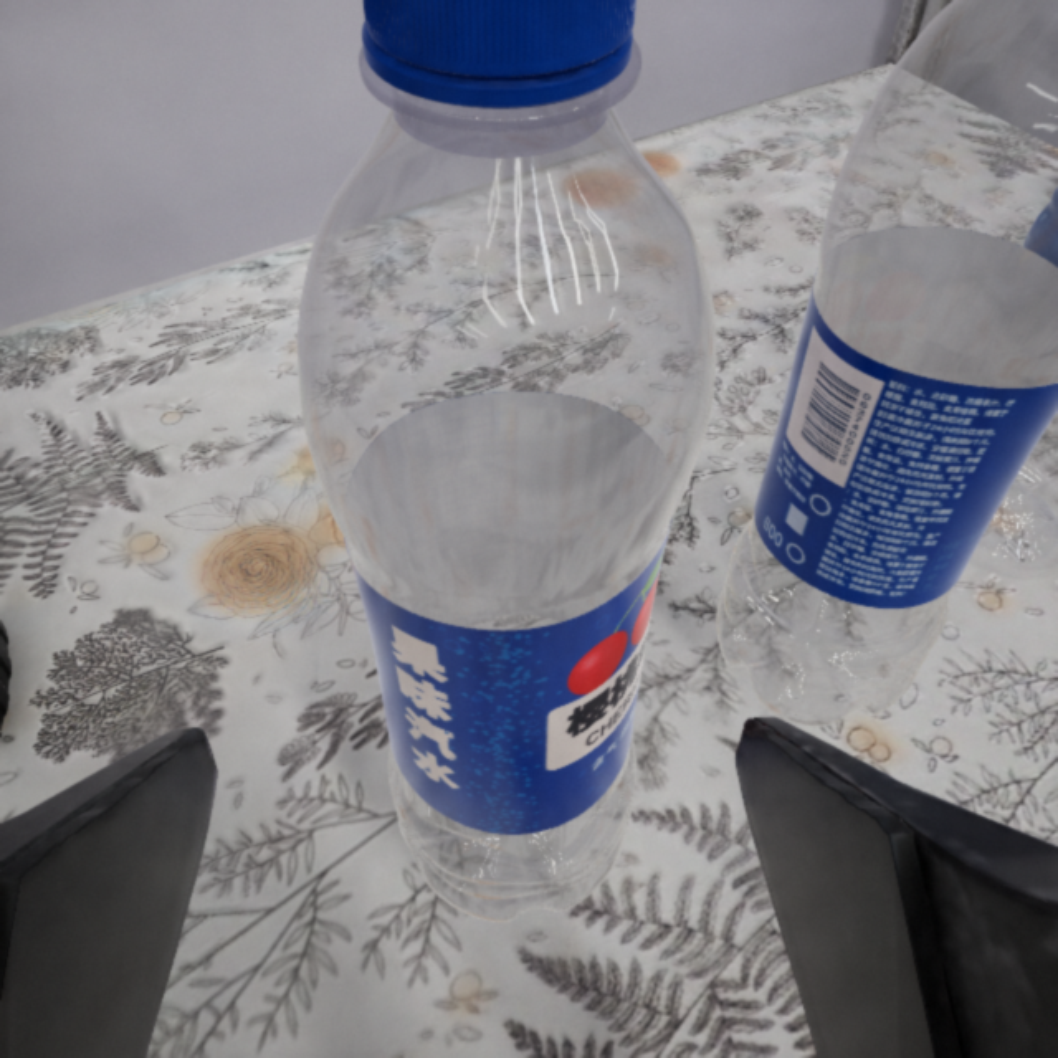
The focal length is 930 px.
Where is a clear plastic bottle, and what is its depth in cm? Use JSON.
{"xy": [462, 473], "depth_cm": 11.7}
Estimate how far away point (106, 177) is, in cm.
44.8
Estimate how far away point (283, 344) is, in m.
0.416
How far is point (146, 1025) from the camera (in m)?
0.122
